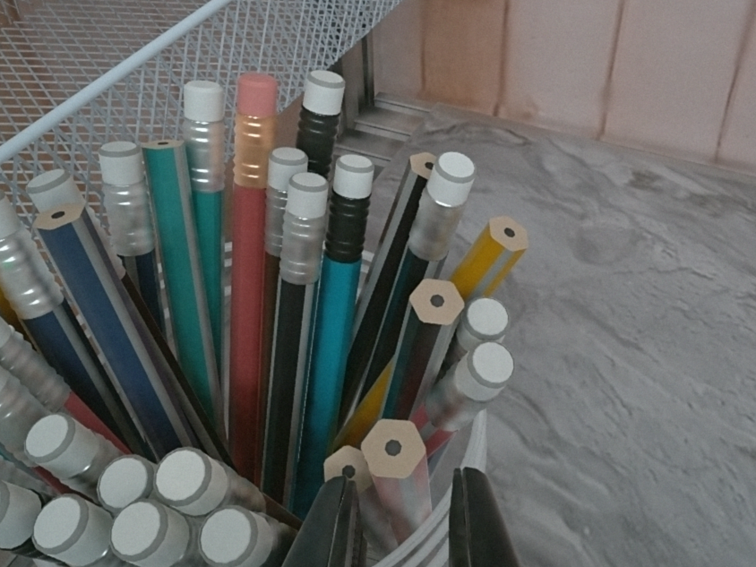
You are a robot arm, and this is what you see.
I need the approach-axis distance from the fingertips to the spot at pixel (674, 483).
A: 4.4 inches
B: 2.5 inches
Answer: A
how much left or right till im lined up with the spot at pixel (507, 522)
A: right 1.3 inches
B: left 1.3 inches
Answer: A
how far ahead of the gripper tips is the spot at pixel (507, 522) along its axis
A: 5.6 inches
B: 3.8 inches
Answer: B
